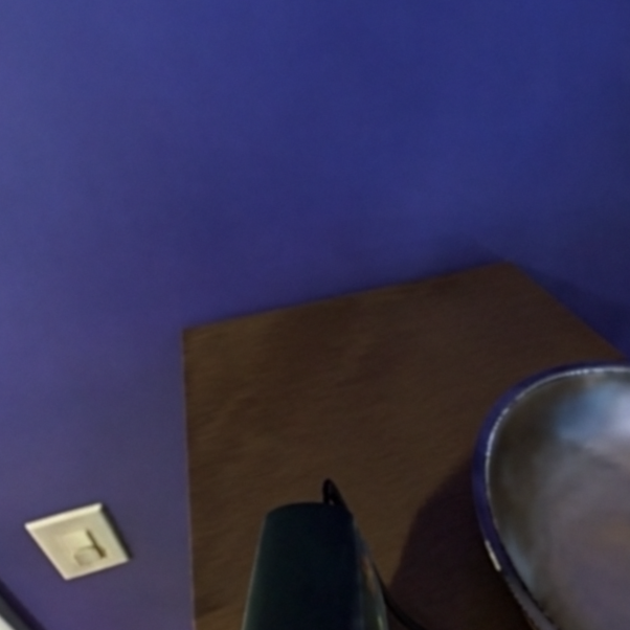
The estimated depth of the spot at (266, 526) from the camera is 16.5 cm.
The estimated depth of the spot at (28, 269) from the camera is 42.4 cm.
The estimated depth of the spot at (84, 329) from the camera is 46.8 cm.
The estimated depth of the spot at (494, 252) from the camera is 53.3 cm.
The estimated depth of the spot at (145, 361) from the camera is 50.6 cm.
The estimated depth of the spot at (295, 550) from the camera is 15.2 cm.
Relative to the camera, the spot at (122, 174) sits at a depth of 39.5 cm.
